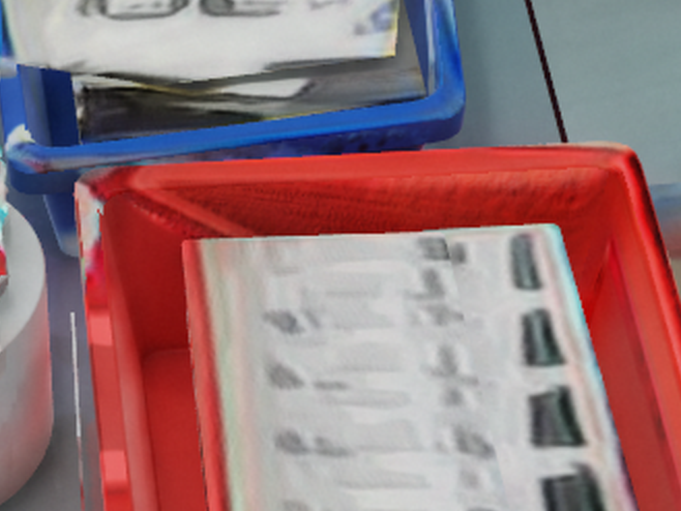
The point at (139, 203) has a depth from the camera of 918 mm.
From where the picture was taken, the point at (354, 251) is about 907 mm away.
Measured point to point, the point at (214, 81) and the point at (619, 272) are 181 mm apart.
From the lens, the point at (619, 272) is about 923 mm away.
The distance of the point at (315, 491) from the point at (110, 29) is about 244 mm.
Between the point at (214, 81) and the point at (315, 491), the object deeper in the scene is the point at (214, 81).
The point at (338, 218) is at a depth of 933 mm.
